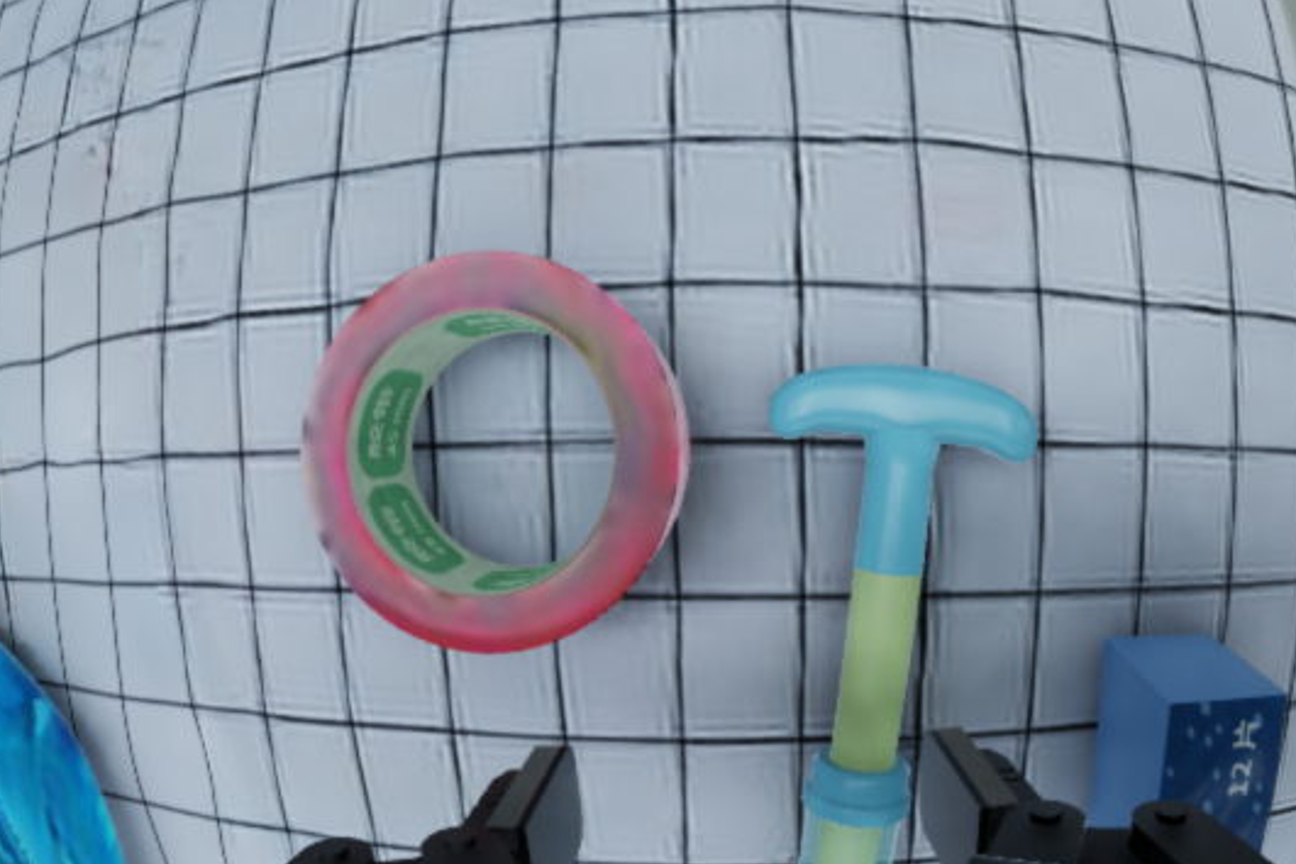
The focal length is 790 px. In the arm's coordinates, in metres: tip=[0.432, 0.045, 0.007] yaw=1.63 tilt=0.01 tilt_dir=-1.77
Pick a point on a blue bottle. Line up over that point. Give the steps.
Blue bottle: at (40, 813)
Where the gripper would land: (744, 647)
Offset right in the picture ≈ -0.277 m
Offset up in the picture ≈ -0.058 m
Picture right, in the arm's axes = (cos(yaw), sin(yaw)) = (cos(1.63), sin(1.63)) = (-0.059, 0.998)
Picture up, in the arm's axes = (-sin(yaw), cos(yaw)) = (-0.998, -0.059)
Move = offset right × picture right + offset up × picture up = -0.277 × (-0.059, 0.998) + (-0.058) × (-0.998, -0.059) = (0.074, -0.273) m
New position = tip + move = (0.432, 0.045) + (0.074, -0.273) = (0.506, -0.228) m
Length of the move = √(0.074² + (-0.273)²) = 0.283 m
Lined up before the move (within 0.02 m)? 0.283 ≥ 0.02, so no
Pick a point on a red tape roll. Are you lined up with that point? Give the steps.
Red tape roll: at (350, 445)
Where the gripper would land: (744, 647)
Offset right in the picture ≈ -0.105 m
Offset up in the picture ≈ 0.070 m
Picture right, in the arm's axes = (cos(yaw), sin(yaw)) = (cos(1.63), sin(1.63)) = (-0.059, 0.998)
Picture up, in the arm's axes = (-sin(yaw), cos(yaw)) = (-0.998, -0.059)
Move = offset right × picture right + offset up × picture up = -0.105 × (-0.059, 0.998) + 0.070 × (-0.998, -0.059) = (-0.064, -0.109) m
New position = tip + move = (0.432, 0.045) + (-0.064, -0.109) = (0.368, -0.064) m
Length of the move = √((-0.064)² + (-0.109)²) = 0.126 m
Lined up (within 0.02 m)? 0.126 ≥ 0.02, so no
